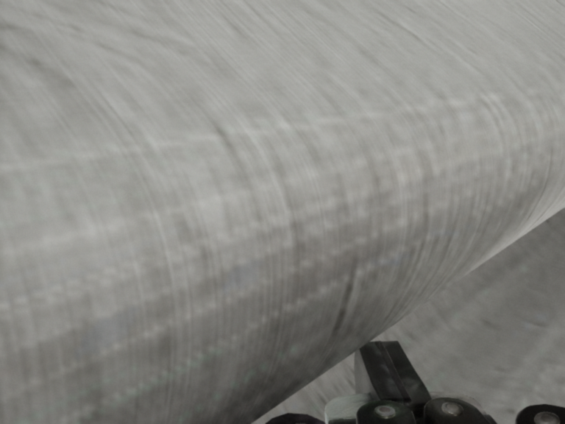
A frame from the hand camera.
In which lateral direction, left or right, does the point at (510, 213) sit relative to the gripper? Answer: Pretty sure it's right.
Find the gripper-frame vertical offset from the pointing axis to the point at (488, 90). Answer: 80 millimeters up in the tool frame.
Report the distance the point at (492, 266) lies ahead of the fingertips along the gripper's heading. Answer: About 346 millimeters.
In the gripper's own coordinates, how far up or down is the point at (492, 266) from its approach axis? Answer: Shift 67 millimeters down.
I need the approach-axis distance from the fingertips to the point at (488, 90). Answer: 13 millimeters ahead.
